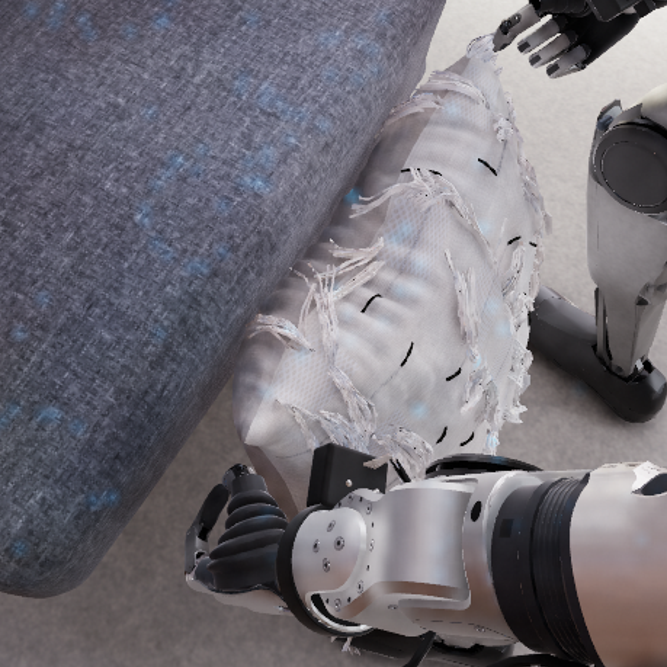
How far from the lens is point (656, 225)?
28.77 inches

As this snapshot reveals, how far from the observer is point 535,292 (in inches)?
31.02

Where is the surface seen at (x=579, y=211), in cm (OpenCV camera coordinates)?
(32.1, -16.6, 110.1)

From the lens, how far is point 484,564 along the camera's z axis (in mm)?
285

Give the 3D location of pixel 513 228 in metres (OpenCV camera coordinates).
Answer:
(0.144, -0.087, 0.669)

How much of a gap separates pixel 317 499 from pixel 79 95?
347mm

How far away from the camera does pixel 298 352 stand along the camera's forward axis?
532 mm

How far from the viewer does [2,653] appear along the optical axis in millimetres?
771

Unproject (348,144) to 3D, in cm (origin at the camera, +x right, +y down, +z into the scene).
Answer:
(0.9, -14.4, 60.0)

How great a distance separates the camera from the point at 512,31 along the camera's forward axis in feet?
2.285

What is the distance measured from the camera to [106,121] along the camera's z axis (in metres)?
0.547

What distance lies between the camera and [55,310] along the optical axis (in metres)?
0.484

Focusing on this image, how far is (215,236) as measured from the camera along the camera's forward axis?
0.523 metres

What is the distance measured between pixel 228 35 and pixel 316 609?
1.408ft
